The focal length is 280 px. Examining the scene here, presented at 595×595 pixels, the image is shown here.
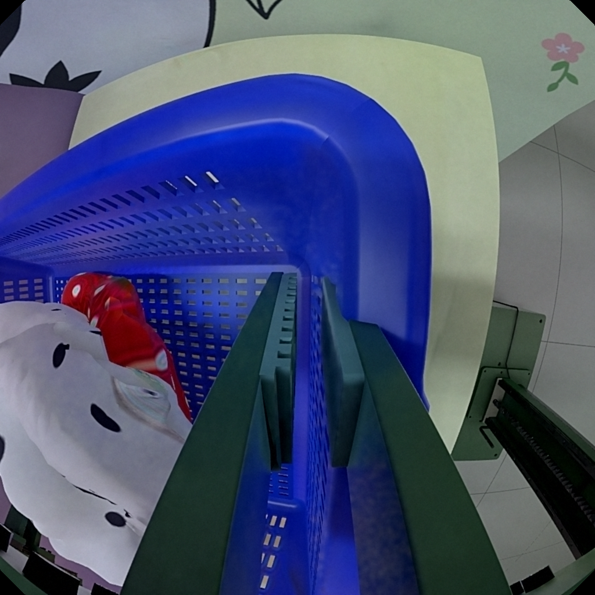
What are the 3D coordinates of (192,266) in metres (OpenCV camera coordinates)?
(-0.067, -0.020, 0.169)

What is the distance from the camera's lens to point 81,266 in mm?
192

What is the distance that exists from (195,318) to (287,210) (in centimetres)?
11.1

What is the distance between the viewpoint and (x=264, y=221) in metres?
0.10

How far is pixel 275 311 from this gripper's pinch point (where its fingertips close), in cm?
2.9

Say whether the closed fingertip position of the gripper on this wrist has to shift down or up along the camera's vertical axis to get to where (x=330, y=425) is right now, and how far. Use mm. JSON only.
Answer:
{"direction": "down", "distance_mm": 20}

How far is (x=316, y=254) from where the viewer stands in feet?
0.36

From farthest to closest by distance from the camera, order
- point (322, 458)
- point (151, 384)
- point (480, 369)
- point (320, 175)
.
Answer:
point (480, 369) → point (151, 384) → point (322, 458) → point (320, 175)

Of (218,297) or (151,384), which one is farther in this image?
(218,297)

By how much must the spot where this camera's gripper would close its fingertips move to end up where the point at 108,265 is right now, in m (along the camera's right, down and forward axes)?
(-0.152, -0.030, 0.102)

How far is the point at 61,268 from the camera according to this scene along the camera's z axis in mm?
201

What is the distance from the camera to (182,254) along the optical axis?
0.526ft

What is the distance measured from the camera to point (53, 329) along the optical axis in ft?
0.30

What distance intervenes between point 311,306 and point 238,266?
5.0cm

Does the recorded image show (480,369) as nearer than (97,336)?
No

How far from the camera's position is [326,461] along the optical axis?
73 mm

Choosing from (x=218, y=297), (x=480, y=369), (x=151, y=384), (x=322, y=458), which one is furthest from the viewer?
(x=480, y=369)

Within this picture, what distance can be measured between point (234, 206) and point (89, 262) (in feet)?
0.57

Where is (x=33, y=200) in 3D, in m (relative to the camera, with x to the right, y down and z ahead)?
(-0.105, -0.039, 0.070)

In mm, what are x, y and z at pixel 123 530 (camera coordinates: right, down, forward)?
(-64, 85, 62)

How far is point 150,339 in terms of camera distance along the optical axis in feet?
0.43

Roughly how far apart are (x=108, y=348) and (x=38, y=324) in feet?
0.14

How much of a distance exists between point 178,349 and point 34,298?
0.19 metres

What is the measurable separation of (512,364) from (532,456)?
12.10 inches

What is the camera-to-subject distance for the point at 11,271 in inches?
6.56

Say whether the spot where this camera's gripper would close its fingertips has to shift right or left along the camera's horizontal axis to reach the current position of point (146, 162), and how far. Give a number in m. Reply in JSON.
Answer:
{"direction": "left", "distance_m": 0.043}

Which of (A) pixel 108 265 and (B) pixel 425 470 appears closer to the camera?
(B) pixel 425 470
